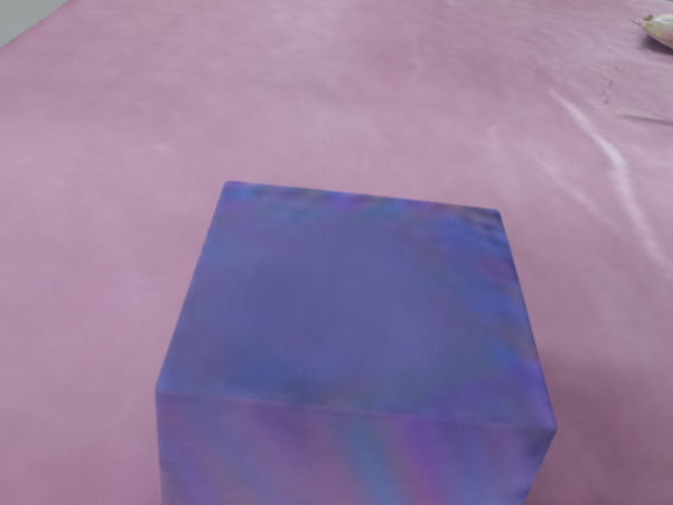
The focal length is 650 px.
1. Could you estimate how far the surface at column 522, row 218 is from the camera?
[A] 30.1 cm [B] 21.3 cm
A
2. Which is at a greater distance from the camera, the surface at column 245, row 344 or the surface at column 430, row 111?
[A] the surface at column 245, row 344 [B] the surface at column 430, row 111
B
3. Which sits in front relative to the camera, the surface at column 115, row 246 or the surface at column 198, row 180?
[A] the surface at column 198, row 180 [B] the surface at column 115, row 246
B
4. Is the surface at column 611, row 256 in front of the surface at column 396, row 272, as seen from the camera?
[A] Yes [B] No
B
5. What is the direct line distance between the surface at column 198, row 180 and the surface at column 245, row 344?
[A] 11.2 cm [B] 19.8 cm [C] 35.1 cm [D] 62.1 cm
B
